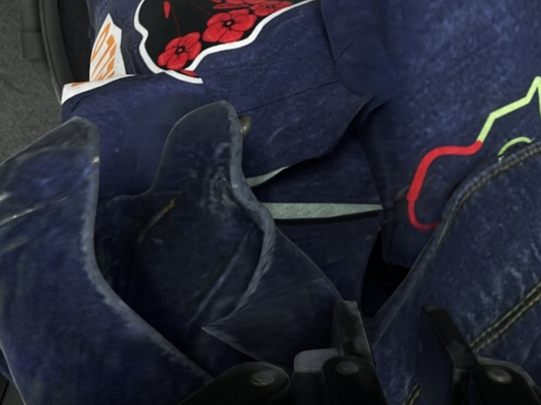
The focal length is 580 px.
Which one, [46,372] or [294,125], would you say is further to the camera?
[294,125]

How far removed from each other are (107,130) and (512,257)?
17.9cm

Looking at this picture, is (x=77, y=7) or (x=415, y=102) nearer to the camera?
(x=415, y=102)

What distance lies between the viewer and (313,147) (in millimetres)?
242

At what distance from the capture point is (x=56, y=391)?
0.187 meters

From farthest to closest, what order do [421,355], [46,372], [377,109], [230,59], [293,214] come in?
[230,59]
[293,214]
[377,109]
[46,372]
[421,355]

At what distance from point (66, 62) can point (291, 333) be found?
45.4cm

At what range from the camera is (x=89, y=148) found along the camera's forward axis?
0.571ft

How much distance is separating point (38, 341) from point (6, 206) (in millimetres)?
42

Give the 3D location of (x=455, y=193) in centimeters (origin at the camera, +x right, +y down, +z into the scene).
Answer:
(6.1, -0.3, 18.9)

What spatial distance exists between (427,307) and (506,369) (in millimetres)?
40

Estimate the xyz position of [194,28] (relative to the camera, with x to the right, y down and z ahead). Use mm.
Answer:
(-40, -92, 306)

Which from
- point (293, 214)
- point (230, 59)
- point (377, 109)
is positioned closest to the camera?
point (377, 109)

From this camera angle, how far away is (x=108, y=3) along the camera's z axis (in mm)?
418

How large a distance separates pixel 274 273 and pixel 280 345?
21 mm

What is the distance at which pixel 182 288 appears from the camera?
0.210 metres

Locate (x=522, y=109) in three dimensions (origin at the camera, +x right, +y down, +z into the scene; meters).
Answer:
(0.092, -0.034, 0.209)

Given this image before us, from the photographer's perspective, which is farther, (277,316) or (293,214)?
(293,214)

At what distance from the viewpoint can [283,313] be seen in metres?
0.167

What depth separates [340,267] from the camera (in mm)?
217

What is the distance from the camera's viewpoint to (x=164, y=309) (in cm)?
21.2

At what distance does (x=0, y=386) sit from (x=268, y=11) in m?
0.337

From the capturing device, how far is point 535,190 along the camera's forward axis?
0.200m
